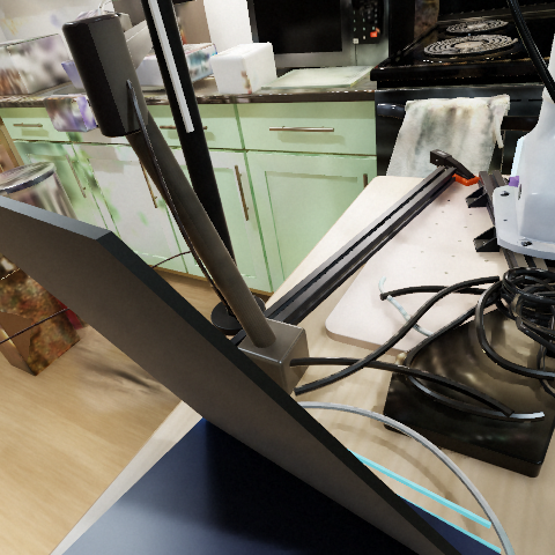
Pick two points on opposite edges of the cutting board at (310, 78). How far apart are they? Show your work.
True span ≈ 28.9 cm
Endpoints: (270, 81), (367, 75)
Span in the image = √((367 - 270)² + (81 - 75)²) = 97 px
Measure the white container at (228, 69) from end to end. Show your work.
True span ≈ 18.4 cm
Endpoints: (214, 73), (275, 64)
Span in the image = √((275 - 214)² + (73 - 64)²) = 62 px
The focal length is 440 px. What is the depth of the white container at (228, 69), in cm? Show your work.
Depth = focal length · true span / span in the image = 440 · 18.4 / 62 = 130.6 cm
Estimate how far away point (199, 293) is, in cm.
198.2
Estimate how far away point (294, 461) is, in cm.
25.3
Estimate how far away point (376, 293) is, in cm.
54.0
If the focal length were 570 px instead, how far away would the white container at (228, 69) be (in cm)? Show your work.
Depth = focal length · true span / span in the image = 570 · 18.4 / 62 = 169.2 cm
